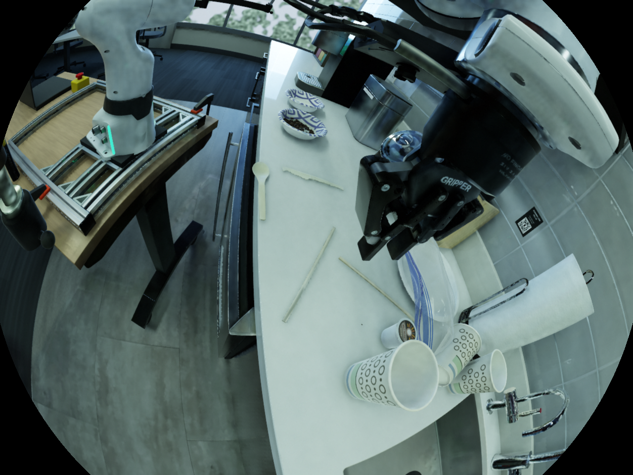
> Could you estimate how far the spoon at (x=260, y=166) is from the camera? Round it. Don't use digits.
forty-five centimetres
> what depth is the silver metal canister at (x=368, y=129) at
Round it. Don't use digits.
seventy centimetres
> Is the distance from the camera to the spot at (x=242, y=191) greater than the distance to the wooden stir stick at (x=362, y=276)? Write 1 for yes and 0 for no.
1
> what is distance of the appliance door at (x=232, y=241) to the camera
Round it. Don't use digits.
thirty-nine centimetres
